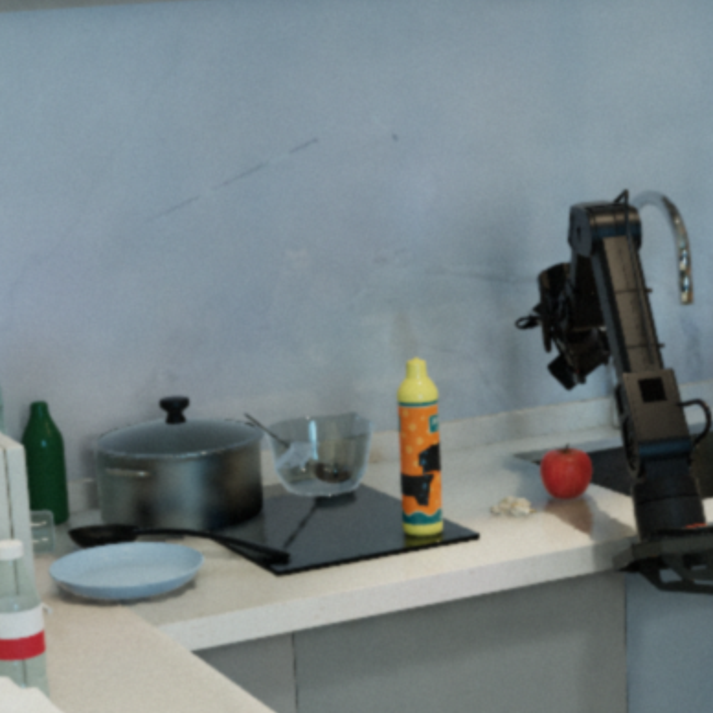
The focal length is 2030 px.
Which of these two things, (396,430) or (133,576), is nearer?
(133,576)

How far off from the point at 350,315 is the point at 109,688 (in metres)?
1.06

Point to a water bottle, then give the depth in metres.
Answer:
(24, 655), 2.024 metres

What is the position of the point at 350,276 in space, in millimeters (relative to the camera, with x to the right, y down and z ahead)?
(-10, -122, 3110)

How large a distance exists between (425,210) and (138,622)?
3.252ft

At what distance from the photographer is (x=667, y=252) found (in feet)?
11.05

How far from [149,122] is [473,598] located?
0.85 metres

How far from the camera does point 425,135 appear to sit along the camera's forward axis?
313.4 cm

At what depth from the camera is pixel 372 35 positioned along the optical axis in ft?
10.07

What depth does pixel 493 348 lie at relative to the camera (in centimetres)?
324.3

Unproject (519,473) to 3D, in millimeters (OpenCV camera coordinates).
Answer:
(243, 175, 3049)

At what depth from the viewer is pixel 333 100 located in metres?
3.06

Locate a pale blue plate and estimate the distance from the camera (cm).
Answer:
[105, 574], 260.0 cm

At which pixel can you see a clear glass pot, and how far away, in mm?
(318, 458), 2901 mm

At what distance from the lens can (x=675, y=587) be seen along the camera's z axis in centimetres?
255.6

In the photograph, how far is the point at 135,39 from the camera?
2.90 metres

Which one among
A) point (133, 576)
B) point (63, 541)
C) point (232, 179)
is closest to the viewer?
point (133, 576)

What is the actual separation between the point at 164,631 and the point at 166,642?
0.07 m

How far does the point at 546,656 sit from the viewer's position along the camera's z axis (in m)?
2.67

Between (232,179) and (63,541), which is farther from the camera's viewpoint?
(232,179)
